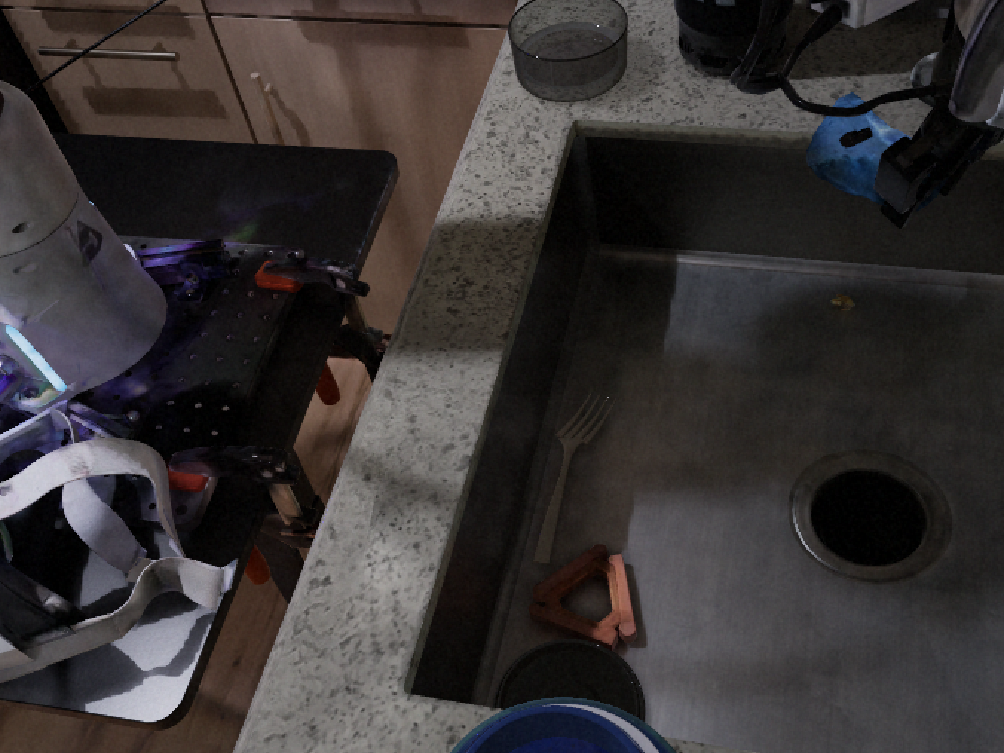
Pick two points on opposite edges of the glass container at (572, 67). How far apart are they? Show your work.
Physical size ≈ 9.7 cm
Edges: (512, 51), (626, 51)
Size in the image = 626 − 512 = 114 px
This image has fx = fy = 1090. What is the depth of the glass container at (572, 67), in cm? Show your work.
Depth = focal length × physical size / size in the image = 1090 × 9.7 / 114 = 92.7 cm
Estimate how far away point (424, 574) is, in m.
0.685
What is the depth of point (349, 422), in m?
1.862
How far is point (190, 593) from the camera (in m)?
0.793
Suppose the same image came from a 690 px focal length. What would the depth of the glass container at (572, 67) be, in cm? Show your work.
Depth = focal length × physical size / size in the image = 690 × 9.7 / 114 = 58.7 cm
